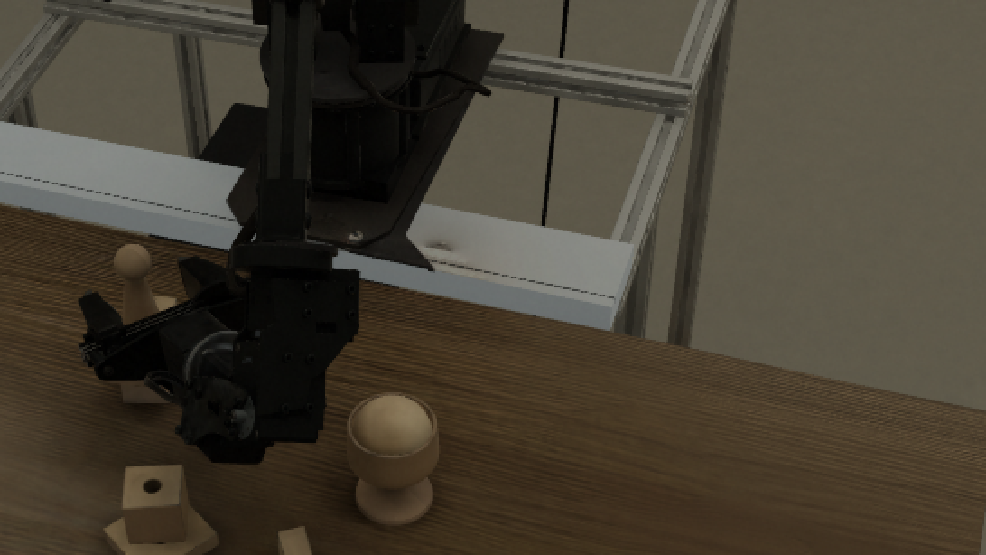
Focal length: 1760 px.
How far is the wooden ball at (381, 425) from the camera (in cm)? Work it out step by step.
Actual size: about 4.1 cm
Edges: (352, 425), (431, 425)
Size in pixels = 431 - 352 = 79 px
Depth = focal length * actual size / size in pixels = 1760 * 4.1 / 79 = 91.3 cm
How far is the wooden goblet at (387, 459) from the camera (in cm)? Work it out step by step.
Actual size: about 4.7 cm
Edges: (348, 459), (438, 459)
Size in pixels = 438 - 348 = 90 px
Depth = focal length * actual size / size in pixels = 1760 * 4.7 / 90 = 91.9 cm
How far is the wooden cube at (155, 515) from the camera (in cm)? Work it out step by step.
Actual size: about 4.1 cm
Edges: (155, 466), (155, 544)
Size in pixels = 544 - 466 = 78 px
Depth = focal length * actual size / size in pixels = 1760 * 4.1 / 78 = 92.5 cm
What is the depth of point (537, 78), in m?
1.253
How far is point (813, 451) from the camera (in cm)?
95.3
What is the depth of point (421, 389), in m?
1.008
